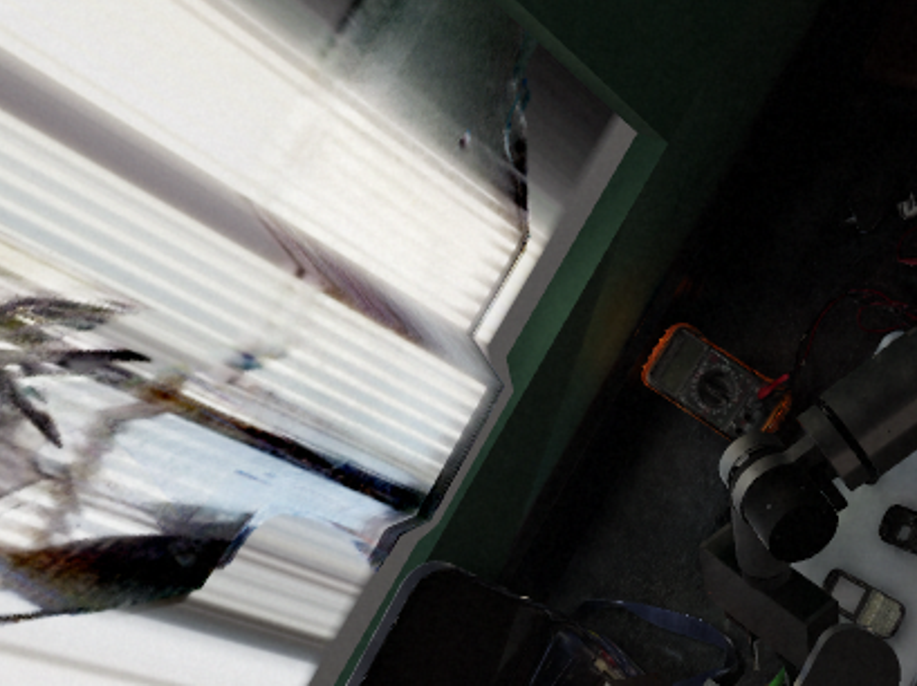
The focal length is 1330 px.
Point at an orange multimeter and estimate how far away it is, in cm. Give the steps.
Location: (687, 368)
Edge pixels: (656, 347), (777, 428)
Size in the image = sqrt((777 - 656)^2 + (428 - 347)^2) = 146 px
Real size ≈ 17.7 cm
Distance = focal length * real size / size in the image = 1330 * 17.7 / 146 = 161.2 cm
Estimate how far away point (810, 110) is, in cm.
178.6
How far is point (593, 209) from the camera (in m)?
1.671
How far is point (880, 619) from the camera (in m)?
1.458
